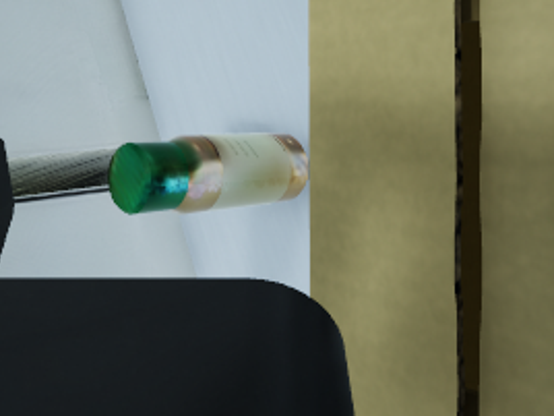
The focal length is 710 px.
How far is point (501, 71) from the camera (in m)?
0.164
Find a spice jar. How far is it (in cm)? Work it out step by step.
Location: (249, 176)
Edges: (237, 134), (239, 206)
Size in the image = sqrt((239 - 237)**2 + (206 - 134)**2) = 72 px
Real size ~ 3.5 cm
Depth = focal length * real size / size in the image = 710 * 3.5 / 72 = 34.5 cm
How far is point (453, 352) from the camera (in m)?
0.165
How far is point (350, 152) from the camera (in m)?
0.190
